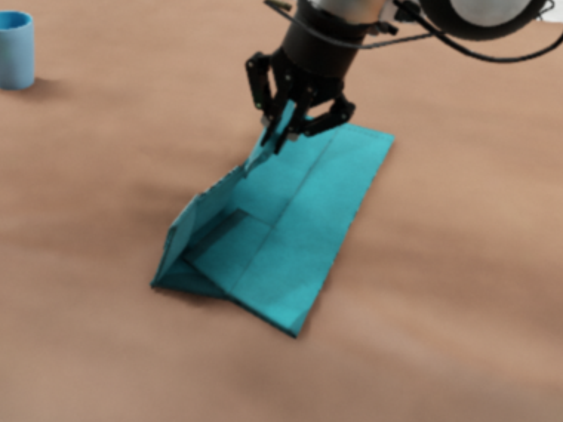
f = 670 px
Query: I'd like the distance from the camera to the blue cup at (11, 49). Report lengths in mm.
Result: Approximately 957 mm.
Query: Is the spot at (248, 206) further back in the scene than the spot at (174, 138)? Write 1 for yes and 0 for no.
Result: 0
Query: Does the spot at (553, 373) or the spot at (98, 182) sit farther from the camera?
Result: The spot at (98, 182).
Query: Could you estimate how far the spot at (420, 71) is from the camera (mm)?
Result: Approximately 1186 mm.
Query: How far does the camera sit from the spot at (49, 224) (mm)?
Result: Approximately 763 mm.
